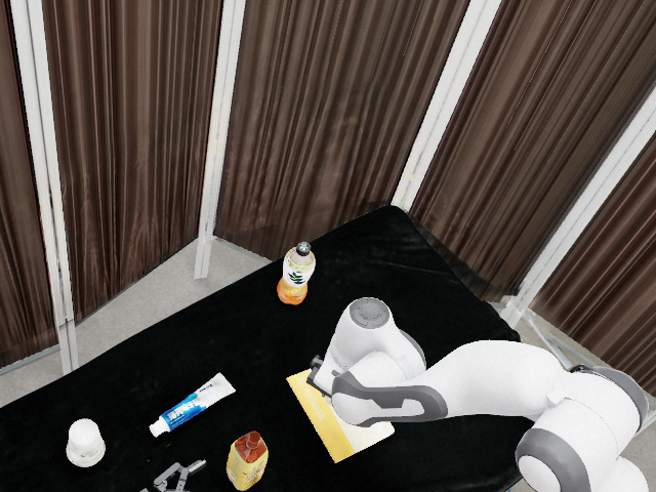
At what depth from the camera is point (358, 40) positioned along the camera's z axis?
1915mm

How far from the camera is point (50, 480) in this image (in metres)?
1.704

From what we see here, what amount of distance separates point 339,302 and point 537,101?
639mm

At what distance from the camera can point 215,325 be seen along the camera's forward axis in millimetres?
1956

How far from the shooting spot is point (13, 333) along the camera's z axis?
2245mm

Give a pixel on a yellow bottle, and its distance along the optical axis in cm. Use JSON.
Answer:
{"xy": [239, 461], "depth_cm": 164.8}

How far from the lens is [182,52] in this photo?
6.342 ft

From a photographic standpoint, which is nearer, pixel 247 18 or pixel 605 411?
pixel 605 411

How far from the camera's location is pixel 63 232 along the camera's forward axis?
2016mm

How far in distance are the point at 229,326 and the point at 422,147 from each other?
62.2cm

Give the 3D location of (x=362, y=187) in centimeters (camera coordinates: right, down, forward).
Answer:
(8.9, -15.3, 228.1)

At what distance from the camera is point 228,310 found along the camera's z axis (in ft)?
6.507

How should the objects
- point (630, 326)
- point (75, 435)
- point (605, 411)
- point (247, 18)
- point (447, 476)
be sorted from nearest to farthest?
point (605, 411) → point (75, 435) → point (447, 476) → point (247, 18) → point (630, 326)

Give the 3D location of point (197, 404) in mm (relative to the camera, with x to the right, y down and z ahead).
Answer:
(-270, 328, 1817)

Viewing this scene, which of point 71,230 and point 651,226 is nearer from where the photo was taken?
point 71,230

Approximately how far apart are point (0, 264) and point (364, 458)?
92.2cm

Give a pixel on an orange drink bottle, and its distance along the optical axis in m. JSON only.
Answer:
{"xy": [290, 282], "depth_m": 1.943}

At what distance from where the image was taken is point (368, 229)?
2182 mm

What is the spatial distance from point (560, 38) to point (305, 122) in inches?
25.66
